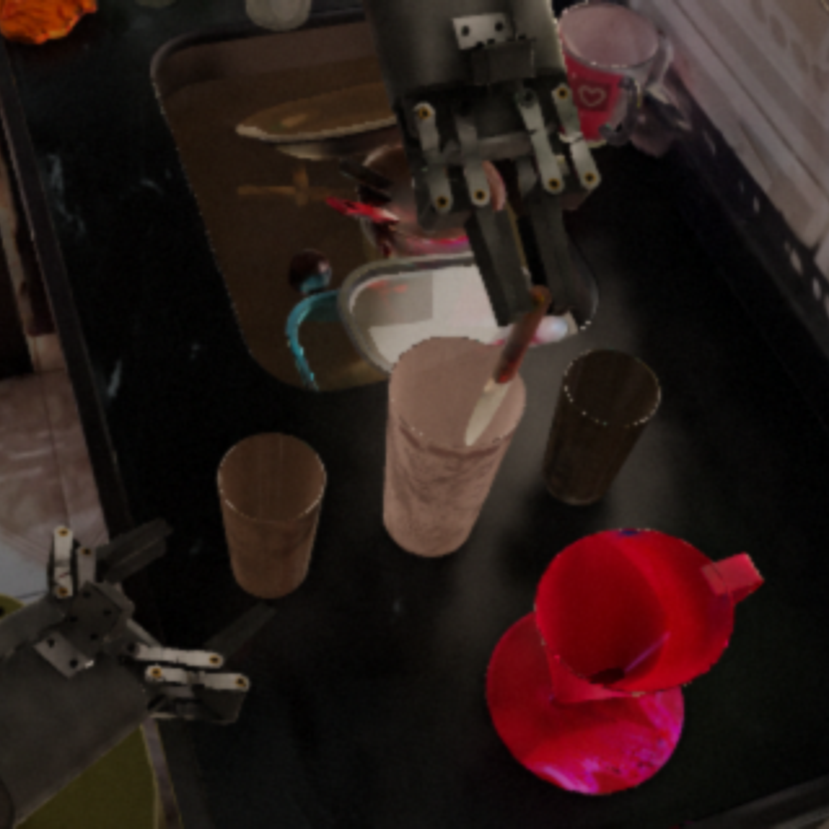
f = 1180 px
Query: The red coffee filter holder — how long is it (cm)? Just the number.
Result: 17.4
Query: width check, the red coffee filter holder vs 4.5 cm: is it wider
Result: yes
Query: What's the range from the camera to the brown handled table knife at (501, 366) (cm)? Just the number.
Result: 64.9
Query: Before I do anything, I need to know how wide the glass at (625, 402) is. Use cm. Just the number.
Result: 5.8
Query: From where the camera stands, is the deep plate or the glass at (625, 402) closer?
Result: glass
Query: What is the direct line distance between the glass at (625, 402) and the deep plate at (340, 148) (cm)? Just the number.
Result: 40.5
